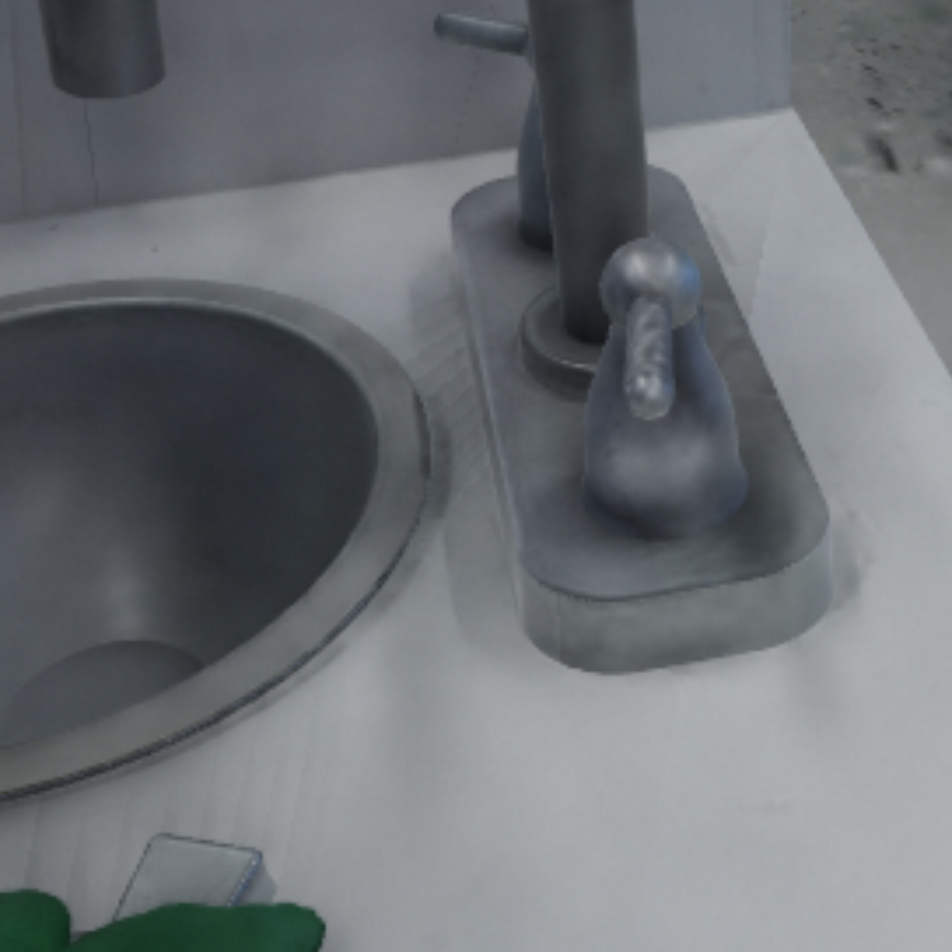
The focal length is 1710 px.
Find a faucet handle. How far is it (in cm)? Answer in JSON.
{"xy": [677, 425], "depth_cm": 28.9}
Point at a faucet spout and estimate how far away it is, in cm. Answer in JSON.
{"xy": [110, 36], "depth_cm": 28.1}
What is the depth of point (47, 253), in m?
0.427
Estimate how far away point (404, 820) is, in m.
0.274
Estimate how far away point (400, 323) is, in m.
0.391
